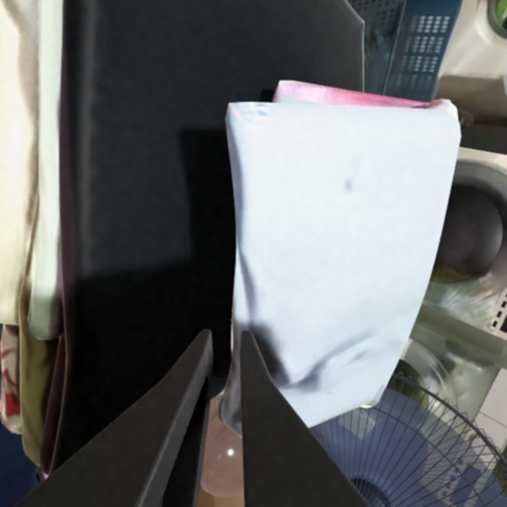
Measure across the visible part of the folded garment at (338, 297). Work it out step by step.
Real size ≈ 16.3 cm
Endpoints: (335, 416), (344, 89)
Size in the image = √((344 - 335)² + (416 - 89)²) = 327 px
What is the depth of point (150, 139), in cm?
18.2
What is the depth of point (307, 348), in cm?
13.9
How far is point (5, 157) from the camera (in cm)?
18.1
